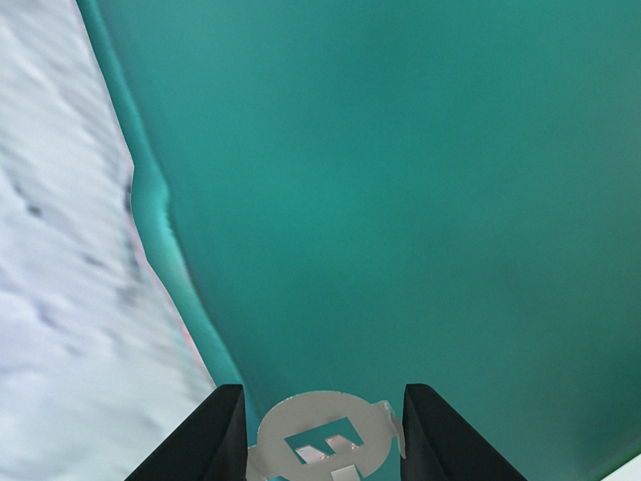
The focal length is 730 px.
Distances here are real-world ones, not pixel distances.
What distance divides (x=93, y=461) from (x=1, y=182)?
0.06m

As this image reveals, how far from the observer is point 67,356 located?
0.16 metres

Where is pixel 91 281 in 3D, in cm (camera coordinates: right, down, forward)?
(-5.2, 0.9, 16.7)

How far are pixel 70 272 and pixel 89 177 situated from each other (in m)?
0.02

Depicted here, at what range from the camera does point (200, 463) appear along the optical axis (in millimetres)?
67

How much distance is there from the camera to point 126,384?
0.559 ft

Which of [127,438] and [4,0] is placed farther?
[127,438]

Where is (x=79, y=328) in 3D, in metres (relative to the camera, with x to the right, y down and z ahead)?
(-0.053, 0.019, 0.162)

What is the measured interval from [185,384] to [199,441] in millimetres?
119

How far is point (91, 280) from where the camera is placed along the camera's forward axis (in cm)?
16.6

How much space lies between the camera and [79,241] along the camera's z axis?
0.538 ft

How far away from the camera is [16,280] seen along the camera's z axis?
152 mm

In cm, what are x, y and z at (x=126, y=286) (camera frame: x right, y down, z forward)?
(-4.6, 1.1, 17.5)

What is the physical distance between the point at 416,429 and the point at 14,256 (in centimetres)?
10.5

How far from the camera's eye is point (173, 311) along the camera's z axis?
187 millimetres

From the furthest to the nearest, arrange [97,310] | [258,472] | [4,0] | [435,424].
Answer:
1. [97,310]
2. [4,0]
3. [258,472]
4. [435,424]

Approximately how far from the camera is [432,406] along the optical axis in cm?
8.2

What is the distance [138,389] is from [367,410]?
9.4 cm

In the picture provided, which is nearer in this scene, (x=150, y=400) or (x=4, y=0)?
(x=4, y=0)

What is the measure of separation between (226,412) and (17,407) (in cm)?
8.6

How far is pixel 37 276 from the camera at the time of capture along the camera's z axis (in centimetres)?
15.6

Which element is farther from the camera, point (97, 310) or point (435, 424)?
point (97, 310)

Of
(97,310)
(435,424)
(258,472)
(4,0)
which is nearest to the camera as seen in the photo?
(435,424)
